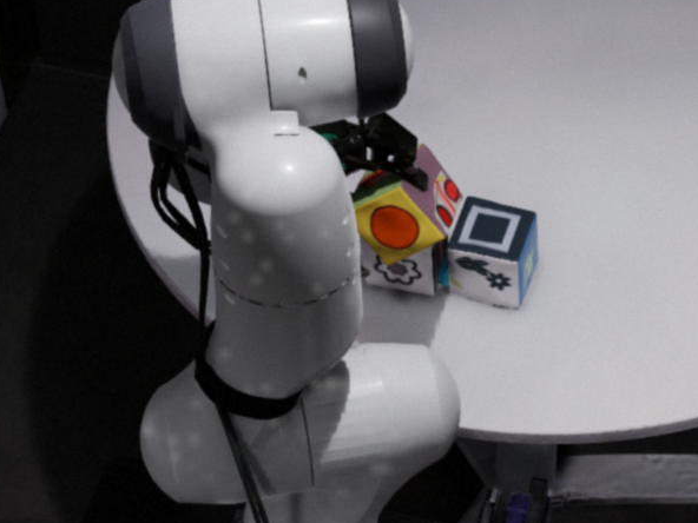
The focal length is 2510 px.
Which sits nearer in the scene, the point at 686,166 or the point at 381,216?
the point at 381,216

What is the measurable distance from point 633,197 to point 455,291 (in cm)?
24.0

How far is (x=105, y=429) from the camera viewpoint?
349.5 cm

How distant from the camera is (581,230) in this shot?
8.887 ft

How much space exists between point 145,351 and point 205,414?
1.660 meters

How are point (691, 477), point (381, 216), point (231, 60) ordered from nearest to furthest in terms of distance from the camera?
point (231, 60), point (381, 216), point (691, 477)

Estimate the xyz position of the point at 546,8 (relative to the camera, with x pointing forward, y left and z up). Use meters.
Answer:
(2.944, -0.232, 0.297)

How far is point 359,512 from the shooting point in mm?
2024

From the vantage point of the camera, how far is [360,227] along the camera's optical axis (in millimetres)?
2461

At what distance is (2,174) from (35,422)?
1.624ft

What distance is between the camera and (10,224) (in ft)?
12.359

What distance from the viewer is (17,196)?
12.489ft

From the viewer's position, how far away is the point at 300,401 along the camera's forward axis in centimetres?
196.0

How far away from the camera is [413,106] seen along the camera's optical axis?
2846 mm

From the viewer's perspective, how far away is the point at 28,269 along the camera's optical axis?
3704 millimetres

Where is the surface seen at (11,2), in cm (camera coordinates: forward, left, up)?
(385.7, 51.9, 39.7)

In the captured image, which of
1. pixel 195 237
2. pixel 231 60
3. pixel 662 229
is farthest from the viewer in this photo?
pixel 662 229

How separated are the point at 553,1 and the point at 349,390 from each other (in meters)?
1.093

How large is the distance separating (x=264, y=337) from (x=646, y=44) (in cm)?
115.2

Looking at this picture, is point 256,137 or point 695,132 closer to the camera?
point 256,137

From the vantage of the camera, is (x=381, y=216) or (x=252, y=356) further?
(x=381, y=216)

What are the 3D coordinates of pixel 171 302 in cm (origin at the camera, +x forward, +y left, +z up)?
(365.2, 25.8, -5.9)

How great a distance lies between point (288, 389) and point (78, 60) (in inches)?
84.11
